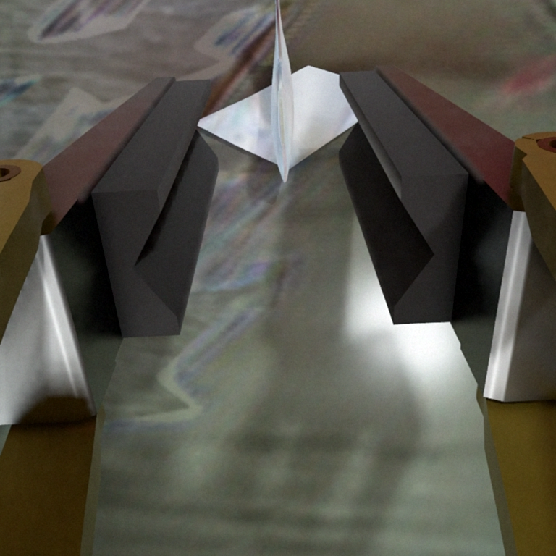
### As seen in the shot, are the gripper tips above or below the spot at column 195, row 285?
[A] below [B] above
B

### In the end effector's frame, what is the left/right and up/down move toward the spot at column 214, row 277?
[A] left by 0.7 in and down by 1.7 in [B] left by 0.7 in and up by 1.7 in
A

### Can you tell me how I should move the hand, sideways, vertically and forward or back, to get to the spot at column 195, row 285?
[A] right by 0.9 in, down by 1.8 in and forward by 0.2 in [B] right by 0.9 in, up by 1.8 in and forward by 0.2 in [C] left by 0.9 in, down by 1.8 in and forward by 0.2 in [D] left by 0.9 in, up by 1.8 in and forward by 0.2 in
C

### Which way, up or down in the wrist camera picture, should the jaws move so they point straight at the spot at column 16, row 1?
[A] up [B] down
A

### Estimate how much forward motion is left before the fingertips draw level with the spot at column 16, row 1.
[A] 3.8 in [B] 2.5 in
B

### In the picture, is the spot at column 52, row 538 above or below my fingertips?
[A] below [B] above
A

